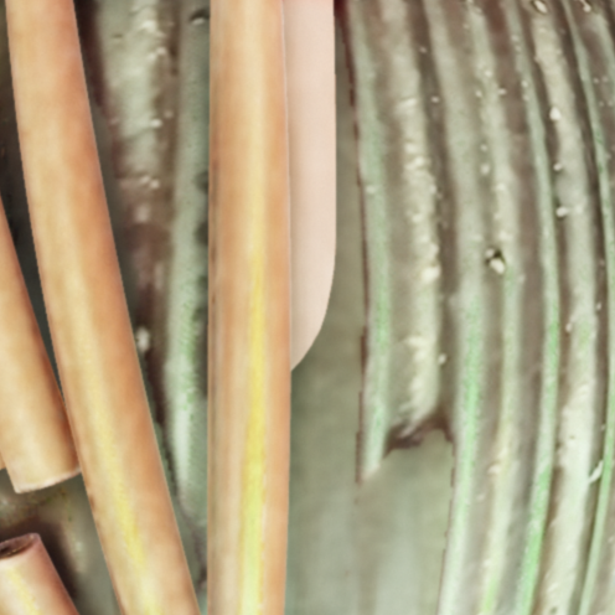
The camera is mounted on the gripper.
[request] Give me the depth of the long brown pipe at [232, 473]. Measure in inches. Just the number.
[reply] 4.7
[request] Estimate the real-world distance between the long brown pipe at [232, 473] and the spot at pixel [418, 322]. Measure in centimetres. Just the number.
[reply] 6.1
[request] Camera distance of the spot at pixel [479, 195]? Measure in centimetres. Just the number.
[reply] 14.9
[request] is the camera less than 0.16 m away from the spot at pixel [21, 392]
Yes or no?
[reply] Yes
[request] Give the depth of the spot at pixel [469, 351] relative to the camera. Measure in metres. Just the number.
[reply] 0.147
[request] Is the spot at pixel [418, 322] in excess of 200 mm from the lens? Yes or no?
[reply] No
